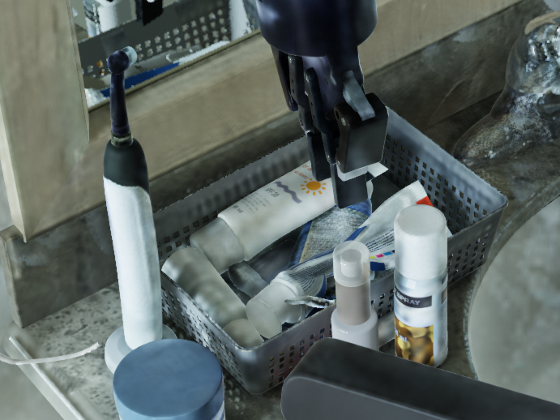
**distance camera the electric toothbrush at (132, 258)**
1.35 m

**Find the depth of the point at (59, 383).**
1.42 m

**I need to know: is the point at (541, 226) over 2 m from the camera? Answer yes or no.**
no

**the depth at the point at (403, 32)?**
1.52 m

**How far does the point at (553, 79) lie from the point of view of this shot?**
1.54 m

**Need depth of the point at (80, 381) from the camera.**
1.42 m

